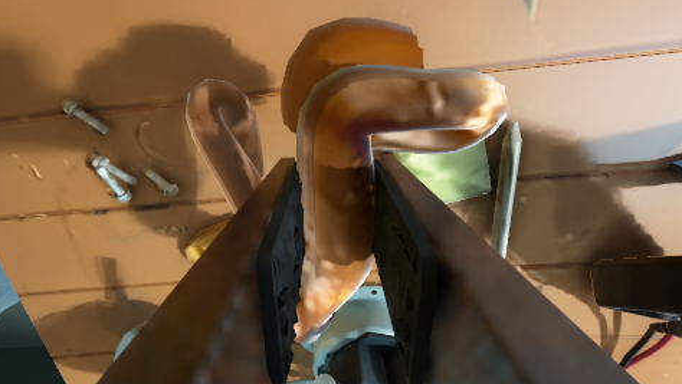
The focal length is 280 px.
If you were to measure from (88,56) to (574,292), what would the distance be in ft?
0.982

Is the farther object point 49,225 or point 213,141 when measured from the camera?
point 49,225

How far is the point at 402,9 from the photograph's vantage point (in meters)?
0.117

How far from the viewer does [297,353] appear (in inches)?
8.21

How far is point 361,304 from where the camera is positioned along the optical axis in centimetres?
18.1

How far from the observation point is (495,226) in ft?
0.517

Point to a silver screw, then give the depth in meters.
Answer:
[74, 107], 0.122 meters

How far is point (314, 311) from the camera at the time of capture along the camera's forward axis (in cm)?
8.6

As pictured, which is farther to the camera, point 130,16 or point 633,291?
point 633,291

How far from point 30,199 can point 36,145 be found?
0.118 ft

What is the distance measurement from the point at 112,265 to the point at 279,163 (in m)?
0.175

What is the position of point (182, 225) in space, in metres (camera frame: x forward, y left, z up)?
(0.161, 0.098, -0.019)

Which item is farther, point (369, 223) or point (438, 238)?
point (369, 223)

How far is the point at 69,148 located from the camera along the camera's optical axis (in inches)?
5.41

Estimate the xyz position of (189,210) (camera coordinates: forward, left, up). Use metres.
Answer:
(0.157, 0.091, -0.010)

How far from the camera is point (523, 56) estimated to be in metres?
0.128

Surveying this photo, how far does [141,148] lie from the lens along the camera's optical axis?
140 millimetres

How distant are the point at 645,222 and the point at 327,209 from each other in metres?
0.194
